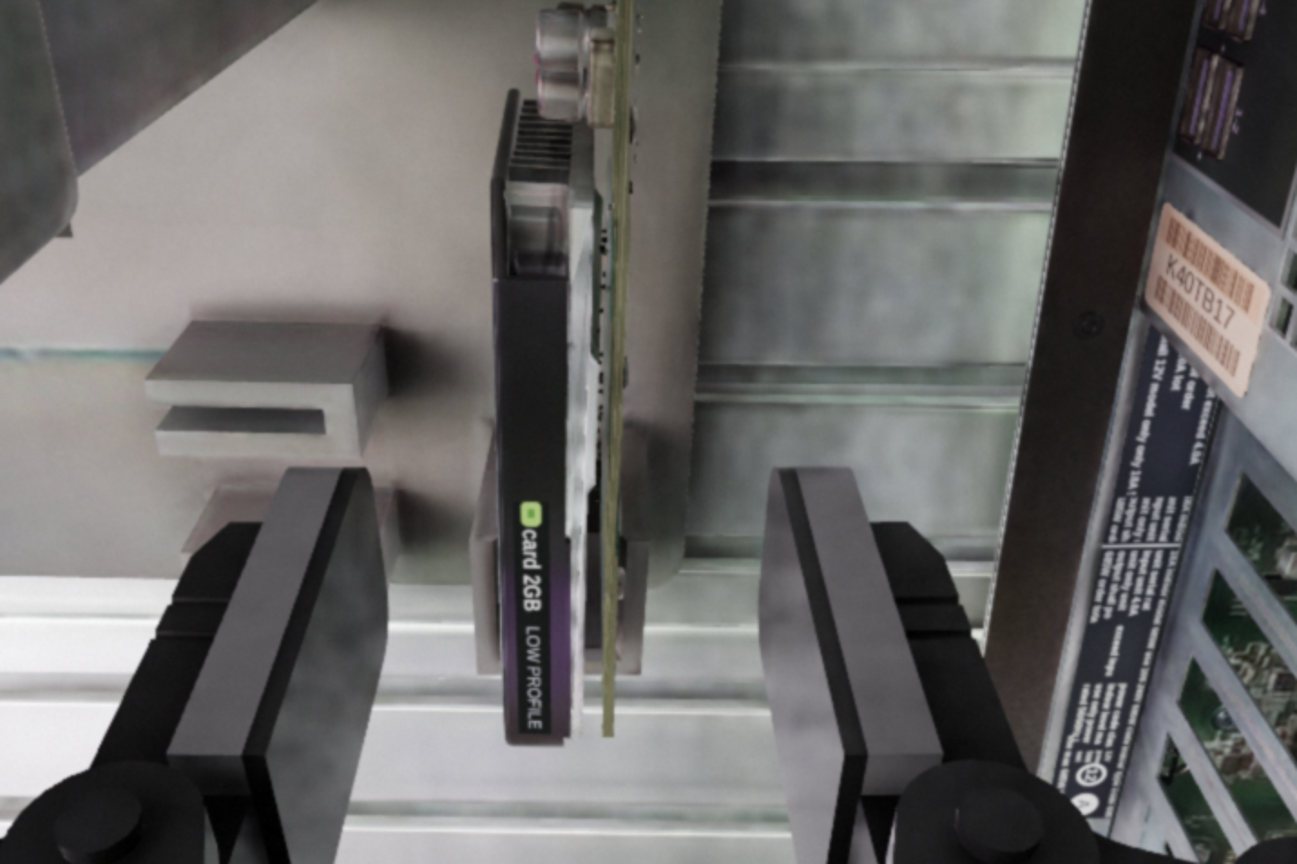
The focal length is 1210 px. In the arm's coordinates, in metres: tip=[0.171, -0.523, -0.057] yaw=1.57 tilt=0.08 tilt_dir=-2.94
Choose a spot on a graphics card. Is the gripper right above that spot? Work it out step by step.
Graphics card: pixel (551, 582)
Where the gripper would land: (584, 382)
Offset right in the image ≈ -0.004 m
Offset up in the image ≈ -0.030 m
Image right, in the arm's axes = (cos(yaw), sin(yaw)) = (cos(1.57), sin(1.57)) = (0.001, 1.000)
Image up, in the arm's axes = (-sin(yaw), cos(yaw)) = (-1.000, 0.001)
Move = offset right × image right + offset up × image up = -0.004 × (0.001, 1.000) + (-0.030) × (-1.000, 0.001) = (0.030, -0.004) m
New position = tip + move = (0.171, -0.523) + (0.030, -0.004) = (0.201, -0.527) m
Length of the move = √(0.030² + (-0.004)²) = 0.030 m
Lined up (within 0.02 m)? 0.030 ≥ 0.02, so no
